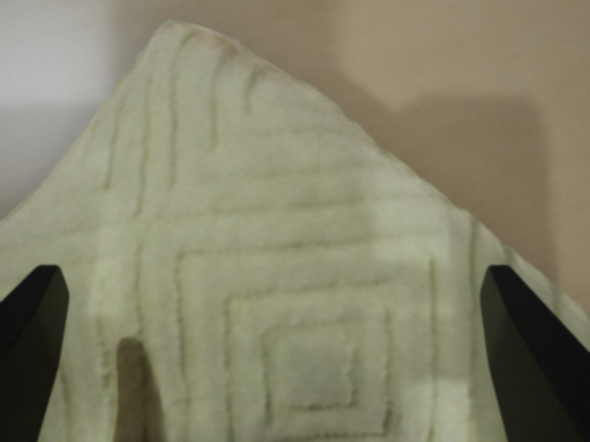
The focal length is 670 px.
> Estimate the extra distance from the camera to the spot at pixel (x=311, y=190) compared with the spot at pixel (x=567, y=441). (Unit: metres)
0.064
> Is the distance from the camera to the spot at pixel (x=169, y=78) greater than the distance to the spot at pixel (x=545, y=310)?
yes
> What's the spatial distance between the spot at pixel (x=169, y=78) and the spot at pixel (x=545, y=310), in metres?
0.115
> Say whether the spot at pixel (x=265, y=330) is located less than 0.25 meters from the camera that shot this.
yes
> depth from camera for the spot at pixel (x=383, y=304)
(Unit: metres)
0.165
